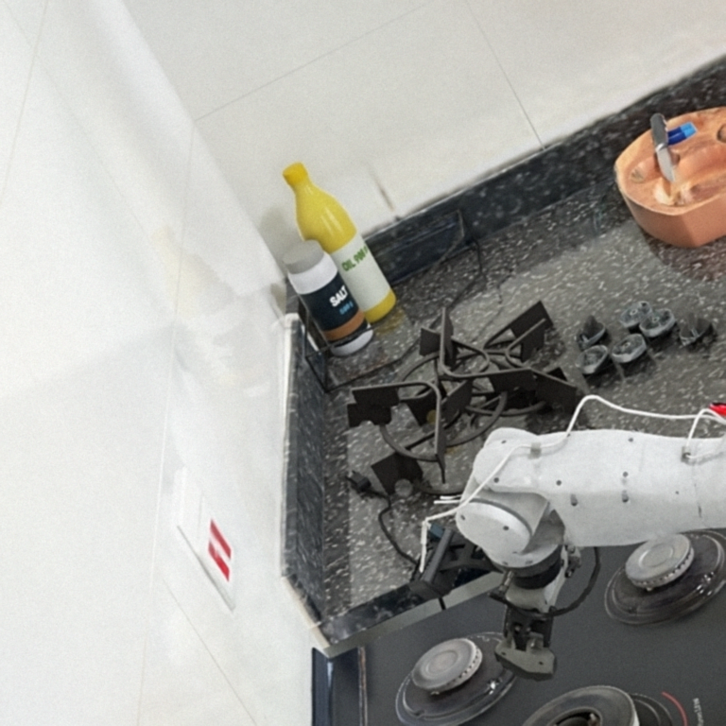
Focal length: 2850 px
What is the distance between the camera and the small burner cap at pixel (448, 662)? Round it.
Close to 303 centimetres.

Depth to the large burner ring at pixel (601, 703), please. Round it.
Somewhere near 282 centimetres.

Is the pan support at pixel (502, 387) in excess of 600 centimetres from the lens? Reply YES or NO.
NO

